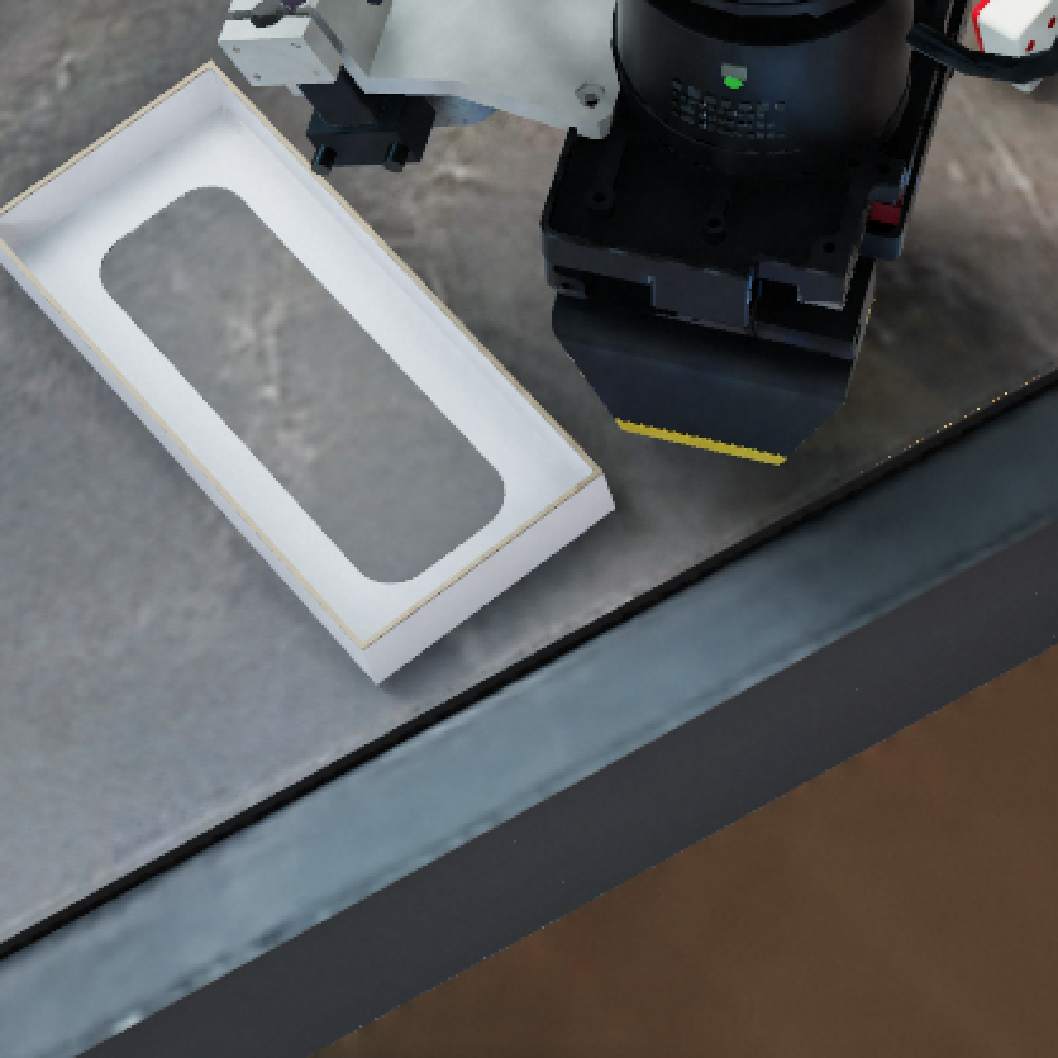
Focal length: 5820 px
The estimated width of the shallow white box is seven centimetres.
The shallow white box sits one hundred twenty-five centimetres from the camera.
